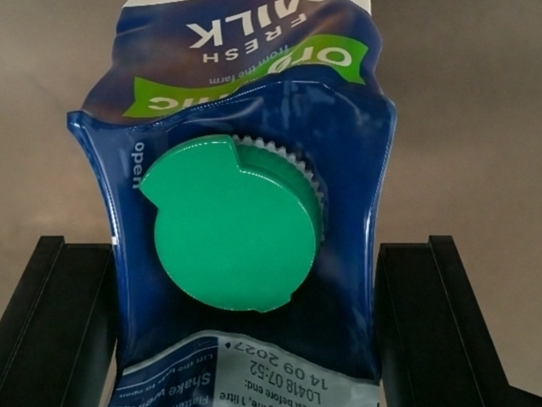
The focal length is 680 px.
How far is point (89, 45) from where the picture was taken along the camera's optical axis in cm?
33.6

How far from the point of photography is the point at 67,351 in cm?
11.3

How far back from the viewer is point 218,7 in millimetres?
175

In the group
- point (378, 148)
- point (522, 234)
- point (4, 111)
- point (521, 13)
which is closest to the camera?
point (378, 148)

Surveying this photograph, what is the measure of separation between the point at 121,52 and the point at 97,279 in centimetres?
5.8

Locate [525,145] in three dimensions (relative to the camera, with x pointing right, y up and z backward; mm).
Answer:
(138, 31, -366)

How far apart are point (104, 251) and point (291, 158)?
0.043 meters

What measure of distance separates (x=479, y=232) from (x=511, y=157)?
0.050m

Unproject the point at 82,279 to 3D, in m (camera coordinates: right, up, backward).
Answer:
(-0.036, -0.015, -0.129)

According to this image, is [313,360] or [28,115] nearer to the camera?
[313,360]

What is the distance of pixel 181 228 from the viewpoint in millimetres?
124

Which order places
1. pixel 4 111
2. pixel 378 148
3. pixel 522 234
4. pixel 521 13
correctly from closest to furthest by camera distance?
pixel 378 148, pixel 521 13, pixel 4 111, pixel 522 234

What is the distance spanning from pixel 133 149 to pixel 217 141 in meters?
0.017

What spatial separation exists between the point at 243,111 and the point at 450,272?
0.165 feet

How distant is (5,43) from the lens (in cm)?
33.6

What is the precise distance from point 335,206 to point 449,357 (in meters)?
0.034

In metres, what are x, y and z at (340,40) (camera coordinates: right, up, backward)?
(0.014, 0.032, -0.132)

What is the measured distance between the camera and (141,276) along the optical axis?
0.419 ft

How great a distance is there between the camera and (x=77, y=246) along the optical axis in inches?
5.44

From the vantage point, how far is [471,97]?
13.83 inches

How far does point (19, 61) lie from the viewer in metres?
0.341

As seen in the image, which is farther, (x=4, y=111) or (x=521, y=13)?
(x=4, y=111)

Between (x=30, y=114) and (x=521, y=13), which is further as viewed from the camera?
(x=30, y=114)
